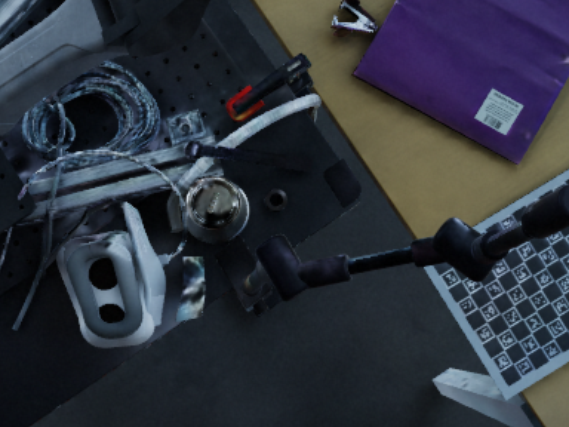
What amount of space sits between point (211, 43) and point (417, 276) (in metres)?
0.952

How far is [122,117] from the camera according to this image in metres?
1.237

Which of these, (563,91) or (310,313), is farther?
(310,313)

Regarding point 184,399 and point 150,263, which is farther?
point 184,399

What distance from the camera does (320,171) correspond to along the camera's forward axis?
125.6 centimetres

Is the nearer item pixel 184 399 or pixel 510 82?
pixel 510 82

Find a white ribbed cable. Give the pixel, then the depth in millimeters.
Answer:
(242, 134), 1208 millimeters

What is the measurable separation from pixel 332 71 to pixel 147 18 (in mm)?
521

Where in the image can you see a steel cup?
(223, 208)

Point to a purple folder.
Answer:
[538, 18]

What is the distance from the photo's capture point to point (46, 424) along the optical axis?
203.8cm

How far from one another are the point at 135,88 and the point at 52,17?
274mm

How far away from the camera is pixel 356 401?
6.755ft

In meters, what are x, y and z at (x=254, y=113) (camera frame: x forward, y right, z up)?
(1.250, -0.034, 0.113)

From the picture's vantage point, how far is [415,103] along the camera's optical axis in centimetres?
137.7

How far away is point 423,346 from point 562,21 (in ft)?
2.798

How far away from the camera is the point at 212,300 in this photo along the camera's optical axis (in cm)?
123.4

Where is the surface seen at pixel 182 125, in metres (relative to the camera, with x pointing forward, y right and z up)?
(1.236, -0.114, 0.099)

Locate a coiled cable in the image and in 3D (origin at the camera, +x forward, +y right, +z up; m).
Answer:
[49,153], at (1.212, -0.259, 0.066)

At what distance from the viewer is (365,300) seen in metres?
2.086

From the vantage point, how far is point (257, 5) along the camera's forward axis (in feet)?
4.601
